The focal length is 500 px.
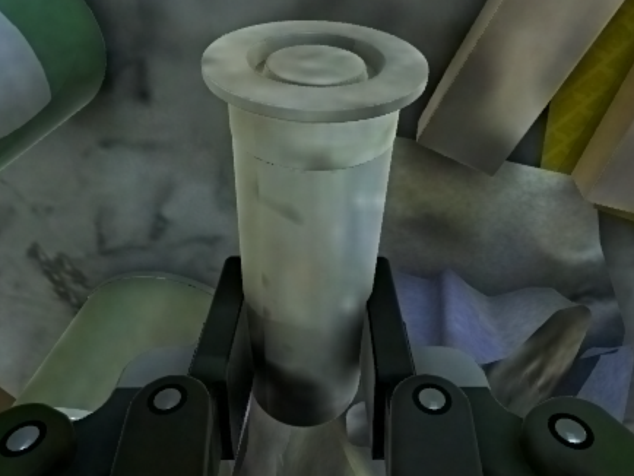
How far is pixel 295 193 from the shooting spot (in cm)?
7.6

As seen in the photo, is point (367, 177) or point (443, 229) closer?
point (367, 177)

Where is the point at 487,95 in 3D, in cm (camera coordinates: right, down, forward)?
(4.4, -3.7, 12.6)

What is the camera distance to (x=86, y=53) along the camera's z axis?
13.5cm

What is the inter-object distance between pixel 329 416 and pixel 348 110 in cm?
8.0

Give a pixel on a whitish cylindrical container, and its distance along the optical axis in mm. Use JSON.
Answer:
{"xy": [311, 302], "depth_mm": 92}

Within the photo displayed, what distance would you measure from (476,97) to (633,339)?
0.126m

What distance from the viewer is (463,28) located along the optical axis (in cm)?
13.1

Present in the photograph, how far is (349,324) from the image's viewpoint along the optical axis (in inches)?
3.97

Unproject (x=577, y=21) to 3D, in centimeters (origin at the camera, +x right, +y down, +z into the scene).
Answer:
(6.1, -5.1, 11.1)

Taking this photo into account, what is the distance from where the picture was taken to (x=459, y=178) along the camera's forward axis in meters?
0.157

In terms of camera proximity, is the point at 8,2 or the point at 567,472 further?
the point at 8,2

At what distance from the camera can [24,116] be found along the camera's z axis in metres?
0.115

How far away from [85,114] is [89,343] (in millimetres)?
78

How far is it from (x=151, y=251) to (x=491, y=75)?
0.141 metres

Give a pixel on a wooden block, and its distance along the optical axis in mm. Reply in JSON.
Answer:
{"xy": [535, 47], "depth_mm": 116}

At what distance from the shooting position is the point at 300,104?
62 millimetres

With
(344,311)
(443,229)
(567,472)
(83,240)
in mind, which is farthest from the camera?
(83,240)

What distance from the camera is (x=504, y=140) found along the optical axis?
0.133 m
